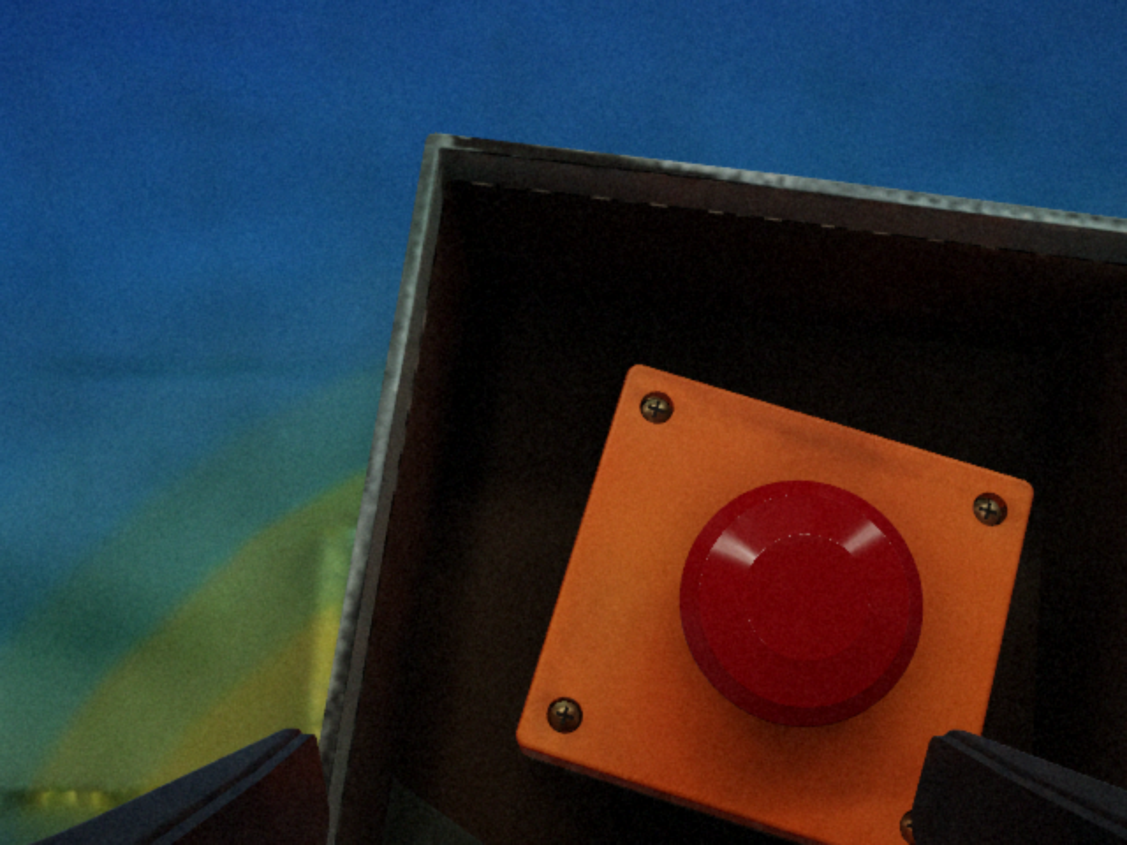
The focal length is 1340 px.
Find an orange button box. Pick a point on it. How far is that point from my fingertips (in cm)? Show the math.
Where the fingertips would meet: at (621, 770), depth ≈ 11.1 cm
Orange button box: at (833, 565), depth ≈ 21.7 cm
Forward = object depth − fingertip depth = 21.7 − 11.1 = 10.6 cm
Right of the fingertips ≈ 3.9 cm
Down from the fingertips ≈ -0.6 cm
Total distance = √(forward² + right² + down²) = √(10.6² + 3.9² + (-0.6)²) = 11.3 cm
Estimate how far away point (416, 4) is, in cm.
34.6
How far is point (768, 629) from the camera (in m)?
0.21
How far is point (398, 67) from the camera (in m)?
0.34
